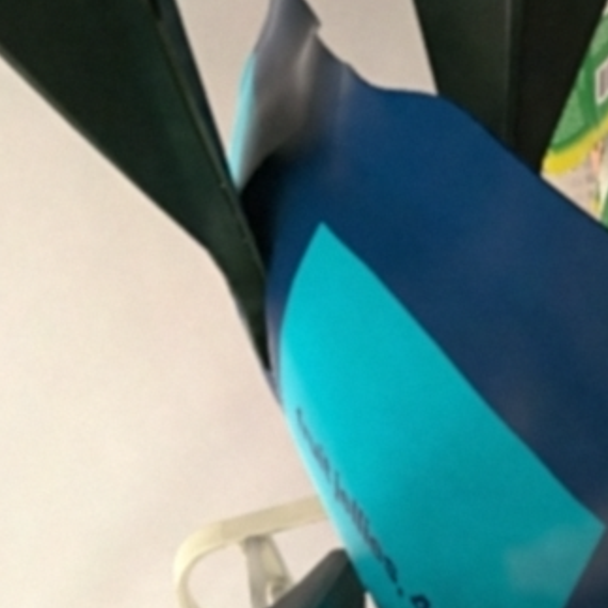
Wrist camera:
**If you stretched a string from the spot at column 236, row 145 straight to the spot at column 300, row 349, how long would it be in inches? Just the number.**
2.5

**If you stretched a string from the spot at column 296, row 70 straight to the spot at column 443, row 593, how long would it be in inches? Just the number.**
3.8

**If you stretched a string from the spot at column 539, row 509 straight to the spot at column 413, row 477, how long would it be in inches? Just the number.**
0.8

**From this vantage point, how far off is the spot at column 539, row 509 in inches? Just the number.**
2.6

